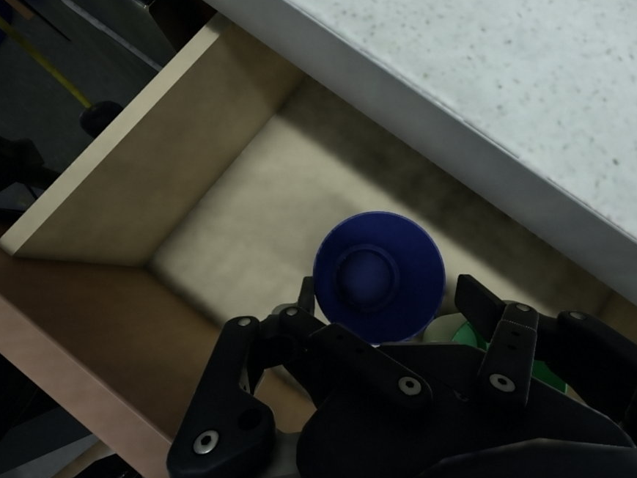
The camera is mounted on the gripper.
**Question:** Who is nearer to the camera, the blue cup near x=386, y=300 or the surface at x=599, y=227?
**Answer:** surface at x=599, y=227

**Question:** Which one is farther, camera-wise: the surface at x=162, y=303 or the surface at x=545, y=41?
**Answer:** surface at x=162, y=303

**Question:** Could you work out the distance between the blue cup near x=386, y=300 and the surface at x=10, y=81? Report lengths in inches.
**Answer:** 67.9

